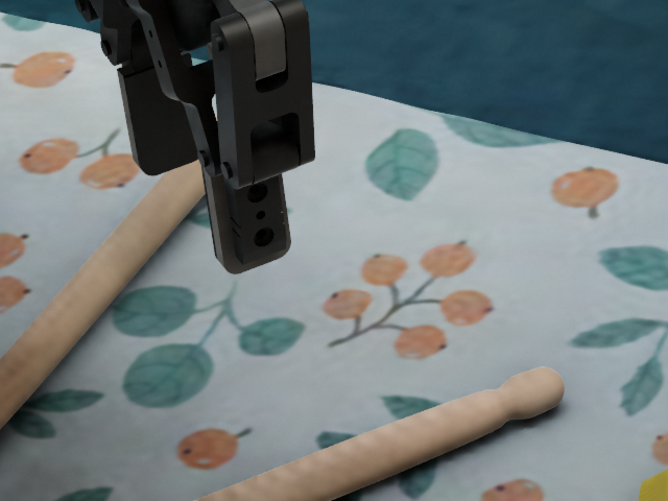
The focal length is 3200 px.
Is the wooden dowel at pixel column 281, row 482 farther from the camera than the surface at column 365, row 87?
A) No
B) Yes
A) No
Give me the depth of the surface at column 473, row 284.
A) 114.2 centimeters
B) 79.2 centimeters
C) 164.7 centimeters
A) 114.2 centimeters
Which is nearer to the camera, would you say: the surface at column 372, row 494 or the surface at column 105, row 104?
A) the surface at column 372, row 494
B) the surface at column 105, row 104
A) the surface at column 372, row 494
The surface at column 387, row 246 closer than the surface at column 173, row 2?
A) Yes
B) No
B) No
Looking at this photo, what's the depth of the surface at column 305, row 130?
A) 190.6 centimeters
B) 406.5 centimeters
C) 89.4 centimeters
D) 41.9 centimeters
C) 89.4 centimeters
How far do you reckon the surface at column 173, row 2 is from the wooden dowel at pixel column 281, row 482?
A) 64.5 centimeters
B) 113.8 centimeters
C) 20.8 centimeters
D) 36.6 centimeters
C) 20.8 centimeters
